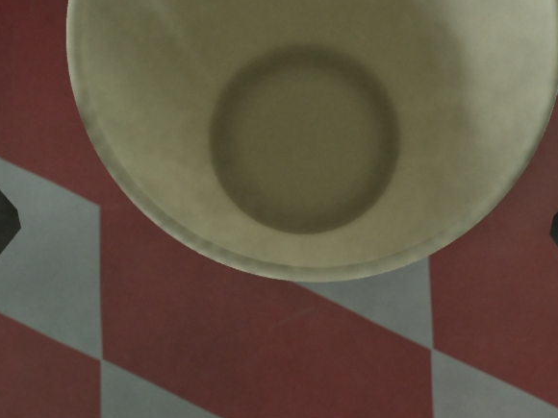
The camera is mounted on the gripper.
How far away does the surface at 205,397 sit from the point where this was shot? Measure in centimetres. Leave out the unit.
17.1
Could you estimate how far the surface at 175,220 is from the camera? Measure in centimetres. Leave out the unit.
8.4
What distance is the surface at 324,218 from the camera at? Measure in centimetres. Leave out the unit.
16.9
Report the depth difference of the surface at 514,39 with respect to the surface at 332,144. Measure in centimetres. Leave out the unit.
-7.6
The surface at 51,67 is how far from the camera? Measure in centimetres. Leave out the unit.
17.7
